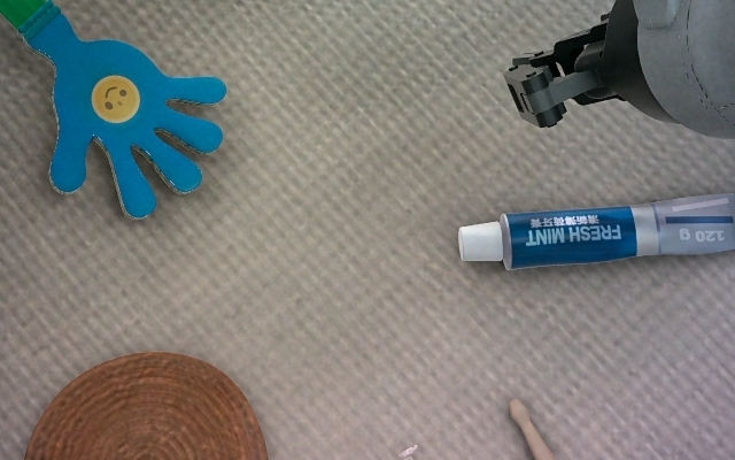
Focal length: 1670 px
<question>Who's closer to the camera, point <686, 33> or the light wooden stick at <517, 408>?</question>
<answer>point <686, 33></answer>
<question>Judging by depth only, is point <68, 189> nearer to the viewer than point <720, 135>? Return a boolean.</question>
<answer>false</answer>
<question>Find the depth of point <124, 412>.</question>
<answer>43.2 inches</answer>
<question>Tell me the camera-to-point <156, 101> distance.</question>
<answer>44.5 inches</answer>
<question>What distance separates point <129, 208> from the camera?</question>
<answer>44.2 inches</answer>
